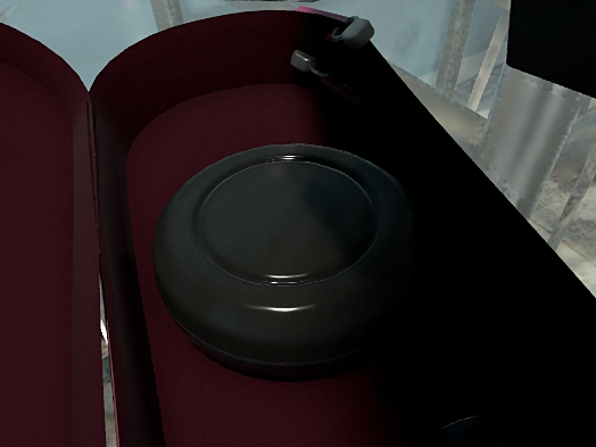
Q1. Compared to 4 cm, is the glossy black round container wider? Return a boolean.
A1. True

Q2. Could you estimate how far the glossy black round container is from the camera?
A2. It's about 10.9 cm away.

